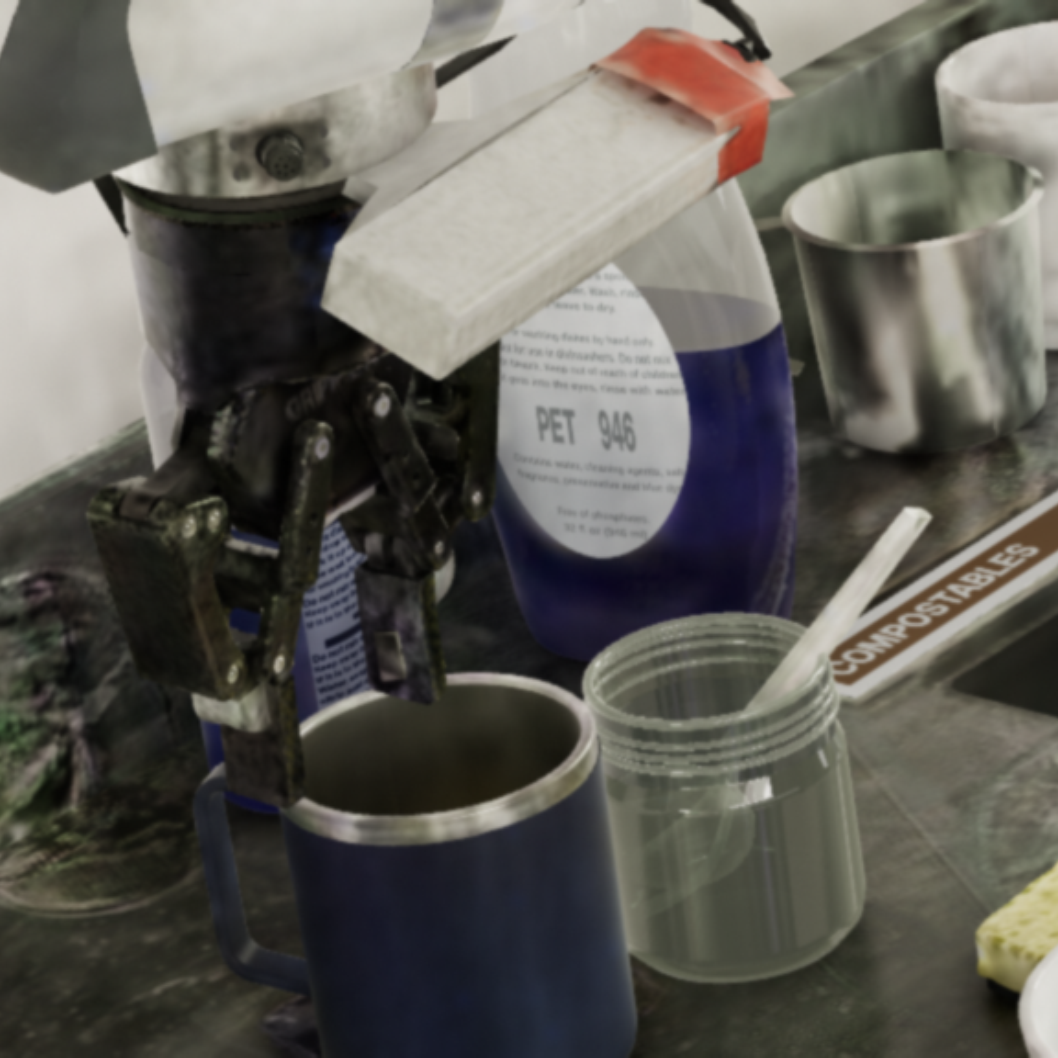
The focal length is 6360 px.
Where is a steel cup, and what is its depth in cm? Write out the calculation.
Position in the image: (913, 348)
Endpoints: (806, 302), (1043, 300)
Size in pixels = sqrt((1043 - 806)^2 + (302 - 300)^2) = 237 px
Real size: about 7.8 cm
Distance from the camera = focal length * real size / size in pixels = 6360 * 7.8 / 237 = 209.3 cm
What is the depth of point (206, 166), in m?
1.550
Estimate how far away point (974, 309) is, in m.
2.077
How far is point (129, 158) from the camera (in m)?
1.433
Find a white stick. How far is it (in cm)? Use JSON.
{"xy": [831, 621], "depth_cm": 177.0}
